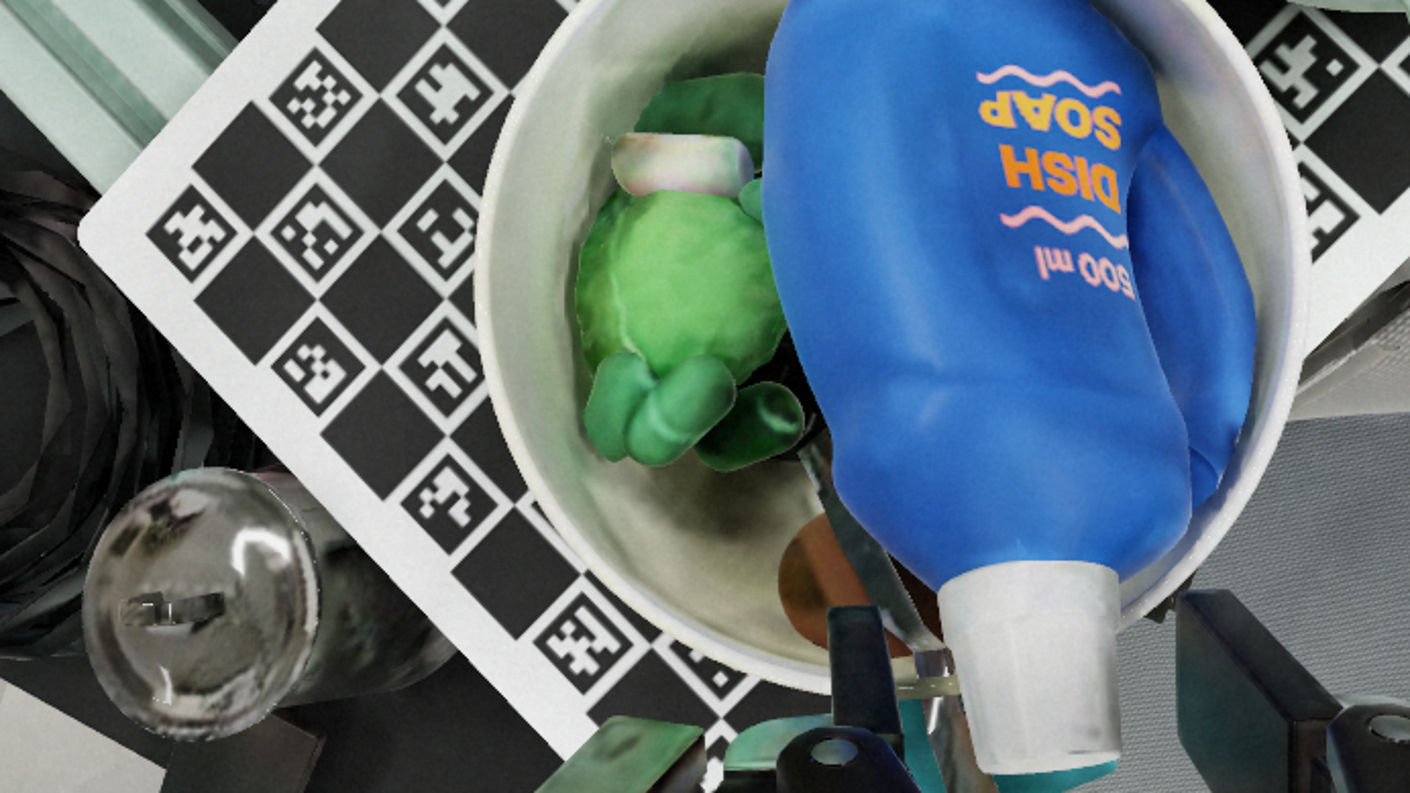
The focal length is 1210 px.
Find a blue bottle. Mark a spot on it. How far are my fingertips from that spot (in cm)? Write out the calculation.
Where the fingertips would meet: pixel (1027, 664), depth ≈ 16.6 cm
Blue bottle: pixel (1009, 327), depth ≈ 16.5 cm
Forward = object depth − fingertip depth = 16.5 − 16.6 = -0.1 cm
Right of the fingertips ≈ -0.3 cm
Down from the fingertips ≈ -4.6 cm
Straight-line distance = √(forward² + right² + down²) = √((-0.1)² + (-0.3)² + (-4.6)²) = 4.6 cm
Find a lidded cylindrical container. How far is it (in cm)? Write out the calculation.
Pixel: (180, 551)
Edges: (201, 468), (201, 741)
Apparent size = 741 − 468 = 273 px
Real size ≈ 5.5 cm
Depth = focal length × real size / apparent size = 1210 × 5.5 / 273 = 24.4 cm
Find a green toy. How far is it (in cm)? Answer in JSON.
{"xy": [685, 321], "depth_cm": 20.8}
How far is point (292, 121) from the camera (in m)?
0.26
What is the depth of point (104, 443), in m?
0.31
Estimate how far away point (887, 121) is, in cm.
17.8
